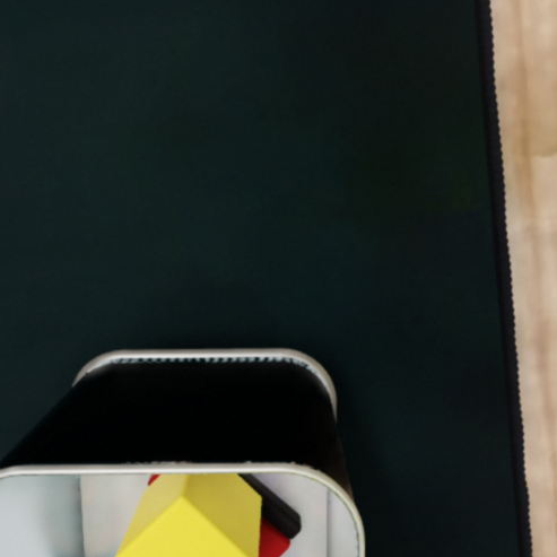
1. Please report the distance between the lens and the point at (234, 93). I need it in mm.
113 mm
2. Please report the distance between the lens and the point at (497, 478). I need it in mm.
143 mm
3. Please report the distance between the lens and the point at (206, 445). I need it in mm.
74 mm
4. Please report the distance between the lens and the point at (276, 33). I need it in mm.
109 mm
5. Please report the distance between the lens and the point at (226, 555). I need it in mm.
87 mm
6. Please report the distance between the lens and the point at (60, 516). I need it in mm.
105 mm
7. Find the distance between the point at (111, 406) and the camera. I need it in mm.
85 mm
